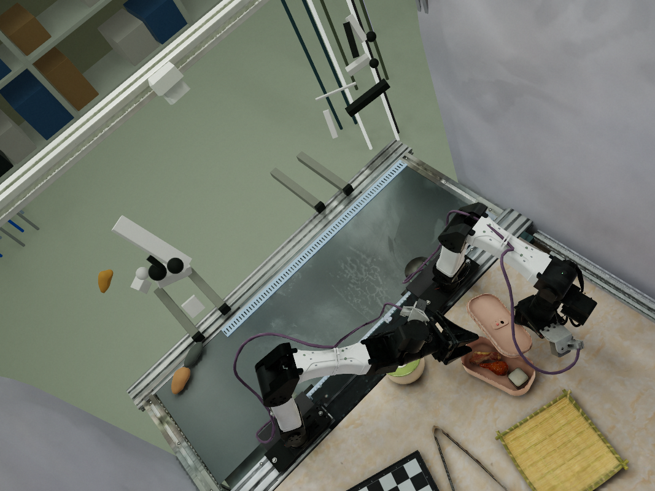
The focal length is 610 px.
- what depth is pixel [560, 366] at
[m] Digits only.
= 1.58
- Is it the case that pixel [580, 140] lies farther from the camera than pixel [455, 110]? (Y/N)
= N.
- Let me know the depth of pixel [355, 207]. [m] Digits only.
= 2.08
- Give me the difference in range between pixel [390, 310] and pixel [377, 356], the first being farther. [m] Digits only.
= 0.42
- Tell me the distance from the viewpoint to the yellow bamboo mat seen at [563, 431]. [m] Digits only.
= 1.49
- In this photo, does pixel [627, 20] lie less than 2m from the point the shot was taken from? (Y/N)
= Y.
